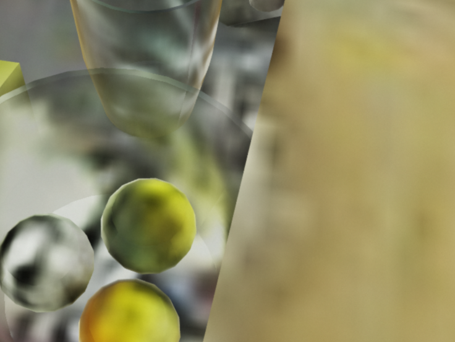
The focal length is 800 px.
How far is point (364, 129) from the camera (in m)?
0.259
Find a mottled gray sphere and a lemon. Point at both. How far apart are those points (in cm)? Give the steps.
Mottled gray sphere: pixel (46, 268), depth ≈ 31.7 cm
Lemon: pixel (123, 334), depth ≈ 30.4 cm
Gap in the image plane ≈ 3.9 cm
Depth gap = 31.7 − 30.4 = 1.3 cm
Distance = √(gap in the image plane² + depth gap²) = √(3.9² + 1.3²) = 4.1 cm
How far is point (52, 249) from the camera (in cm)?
31.9
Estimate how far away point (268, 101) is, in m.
0.263
